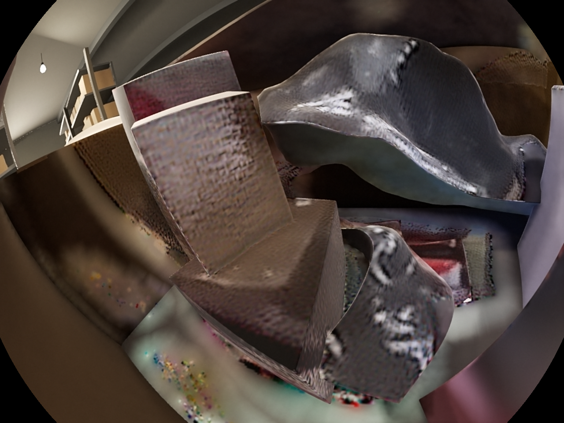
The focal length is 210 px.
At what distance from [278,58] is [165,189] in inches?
9.36

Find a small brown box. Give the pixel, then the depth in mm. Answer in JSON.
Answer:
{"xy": [296, 302], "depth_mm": 110}

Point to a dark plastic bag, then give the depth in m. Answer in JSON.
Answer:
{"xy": [411, 110], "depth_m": 0.181}

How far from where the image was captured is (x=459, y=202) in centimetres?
21.1

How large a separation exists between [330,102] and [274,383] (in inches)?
10.85

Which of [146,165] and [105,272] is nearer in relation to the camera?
[146,165]

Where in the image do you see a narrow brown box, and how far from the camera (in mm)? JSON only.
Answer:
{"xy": [211, 187], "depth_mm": 140}

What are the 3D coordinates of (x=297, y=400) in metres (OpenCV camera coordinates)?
(0.014, 0.169, 0.137)

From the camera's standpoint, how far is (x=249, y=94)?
0.465 feet

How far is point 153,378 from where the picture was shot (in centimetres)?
17.0

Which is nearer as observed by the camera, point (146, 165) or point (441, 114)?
point (146, 165)

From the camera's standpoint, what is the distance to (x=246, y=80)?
29.7cm

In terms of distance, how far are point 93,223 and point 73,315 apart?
0.127m

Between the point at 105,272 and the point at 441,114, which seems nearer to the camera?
the point at 441,114

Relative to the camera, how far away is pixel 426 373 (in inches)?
4.65

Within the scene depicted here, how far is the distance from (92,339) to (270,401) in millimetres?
217

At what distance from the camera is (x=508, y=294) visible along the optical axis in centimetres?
13.0

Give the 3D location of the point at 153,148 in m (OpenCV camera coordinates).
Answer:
(-0.074, -0.036, 0.103)

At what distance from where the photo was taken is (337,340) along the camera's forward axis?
116 millimetres

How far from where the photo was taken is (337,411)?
0.119 m
